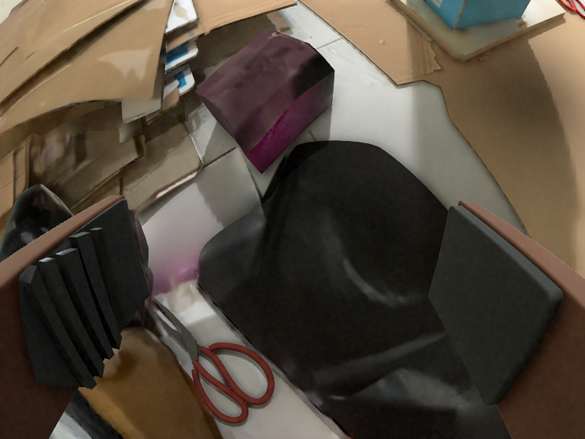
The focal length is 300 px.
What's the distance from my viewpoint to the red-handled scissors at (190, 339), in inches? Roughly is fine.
14 in
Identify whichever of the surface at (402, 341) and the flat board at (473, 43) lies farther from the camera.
The flat board at (473, 43)
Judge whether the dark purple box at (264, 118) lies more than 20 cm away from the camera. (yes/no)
Yes
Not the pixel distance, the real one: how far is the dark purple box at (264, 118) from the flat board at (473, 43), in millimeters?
355 mm
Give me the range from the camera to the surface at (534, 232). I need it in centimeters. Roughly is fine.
31 cm
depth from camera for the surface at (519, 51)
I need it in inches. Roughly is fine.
14 in
